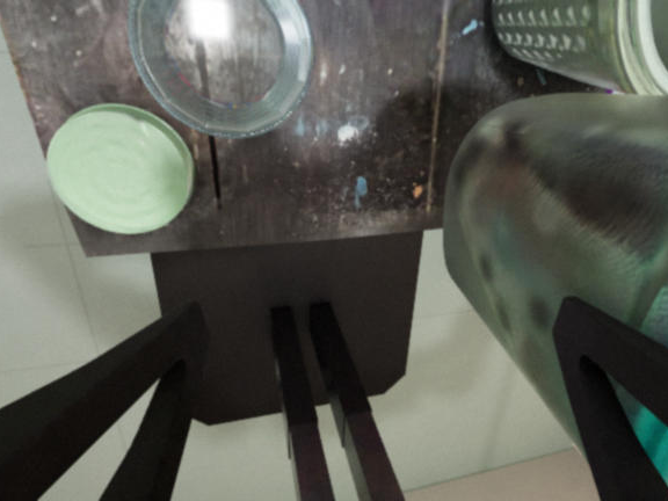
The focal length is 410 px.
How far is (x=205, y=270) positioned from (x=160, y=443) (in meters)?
0.85

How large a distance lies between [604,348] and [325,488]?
0.60 m

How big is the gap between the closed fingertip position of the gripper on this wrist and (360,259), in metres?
0.88

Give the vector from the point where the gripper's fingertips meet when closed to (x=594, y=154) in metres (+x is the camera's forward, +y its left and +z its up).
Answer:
(0.000, -0.061, 0.045)

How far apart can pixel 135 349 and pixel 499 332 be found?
0.13m

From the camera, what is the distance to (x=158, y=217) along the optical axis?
1.098ft

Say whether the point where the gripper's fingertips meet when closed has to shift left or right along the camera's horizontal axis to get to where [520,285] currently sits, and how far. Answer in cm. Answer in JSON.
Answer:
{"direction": "right", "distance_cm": 4.9}

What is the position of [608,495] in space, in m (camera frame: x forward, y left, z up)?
(0.085, -0.059, -0.053)

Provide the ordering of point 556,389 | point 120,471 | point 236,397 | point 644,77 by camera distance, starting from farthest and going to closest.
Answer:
point 236,397, point 644,77, point 556,389, point 120,471

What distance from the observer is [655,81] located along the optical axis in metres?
0.21

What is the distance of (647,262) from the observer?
8.5 cm

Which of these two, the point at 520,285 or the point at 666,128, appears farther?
the point at 520,285

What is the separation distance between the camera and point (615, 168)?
10.2 centimetres

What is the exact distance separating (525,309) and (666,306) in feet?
0.18

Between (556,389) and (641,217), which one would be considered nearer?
(641,217)

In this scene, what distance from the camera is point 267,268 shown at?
94.3 centimetres

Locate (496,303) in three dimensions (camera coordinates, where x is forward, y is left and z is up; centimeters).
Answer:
(15.2, -6.2, -2.0)

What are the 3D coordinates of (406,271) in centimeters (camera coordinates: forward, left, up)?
(103.1, -18.5, -5.4)

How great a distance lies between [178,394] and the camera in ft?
0.33

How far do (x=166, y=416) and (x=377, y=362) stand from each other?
1.09 m

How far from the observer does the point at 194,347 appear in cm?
10.9

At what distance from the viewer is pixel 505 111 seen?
6.61 inches

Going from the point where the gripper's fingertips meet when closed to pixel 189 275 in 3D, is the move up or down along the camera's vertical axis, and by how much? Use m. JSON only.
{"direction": "down", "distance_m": 0.036}

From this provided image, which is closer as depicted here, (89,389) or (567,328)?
(89,389)

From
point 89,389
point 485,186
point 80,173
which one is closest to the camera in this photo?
point 89,389

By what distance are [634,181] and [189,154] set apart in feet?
1.01

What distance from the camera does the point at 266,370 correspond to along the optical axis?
1.07m
